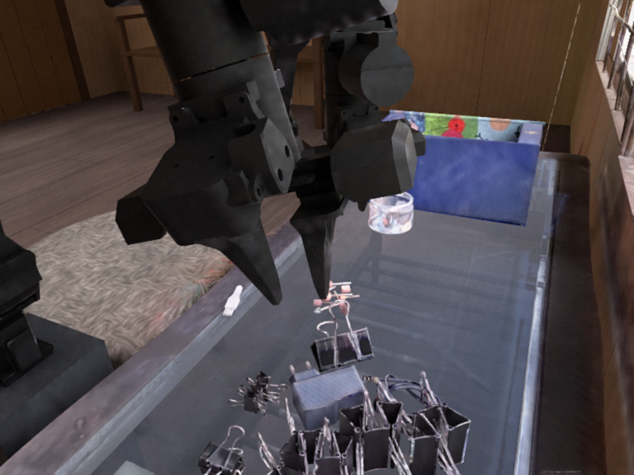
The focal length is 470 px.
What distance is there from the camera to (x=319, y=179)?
0.274 metres

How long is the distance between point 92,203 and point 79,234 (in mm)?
1067

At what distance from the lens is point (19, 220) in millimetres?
1831

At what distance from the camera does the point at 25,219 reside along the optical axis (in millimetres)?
1836

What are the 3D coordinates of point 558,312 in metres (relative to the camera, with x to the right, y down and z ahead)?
(0.300, 0.094, 0.578)

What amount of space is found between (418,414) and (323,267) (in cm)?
18.1

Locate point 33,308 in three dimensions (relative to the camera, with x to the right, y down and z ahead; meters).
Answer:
(-0.469, 0.118, 0.770)

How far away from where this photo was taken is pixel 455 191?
798mm

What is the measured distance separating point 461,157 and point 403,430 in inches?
19.39

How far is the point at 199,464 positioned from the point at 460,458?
0.223 meters

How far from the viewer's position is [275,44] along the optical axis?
73.8 cm

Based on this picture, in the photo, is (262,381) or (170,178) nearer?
(170,178)

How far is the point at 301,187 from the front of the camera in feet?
0.897

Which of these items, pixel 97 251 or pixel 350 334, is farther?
pixel 97 251

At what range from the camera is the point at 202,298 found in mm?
630

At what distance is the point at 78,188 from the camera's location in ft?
6.907

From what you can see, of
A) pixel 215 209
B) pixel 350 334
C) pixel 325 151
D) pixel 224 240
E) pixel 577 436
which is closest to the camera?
pixel 215 209

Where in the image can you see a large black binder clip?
(339, 344)
